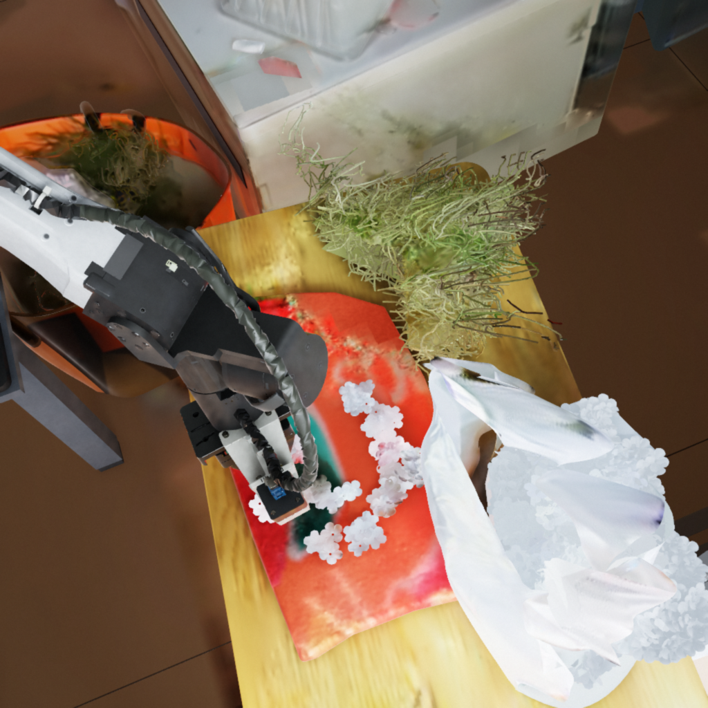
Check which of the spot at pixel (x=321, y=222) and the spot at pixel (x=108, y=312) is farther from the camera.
the spot at pixel (x=321, y=222)
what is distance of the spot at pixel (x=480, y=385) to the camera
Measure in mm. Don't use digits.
five hundred ninety-one millimetres
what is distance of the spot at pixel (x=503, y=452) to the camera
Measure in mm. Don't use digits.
six hundred ninety-two millimetres
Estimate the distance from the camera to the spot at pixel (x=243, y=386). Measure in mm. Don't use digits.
five hundred sixty-one millimetres
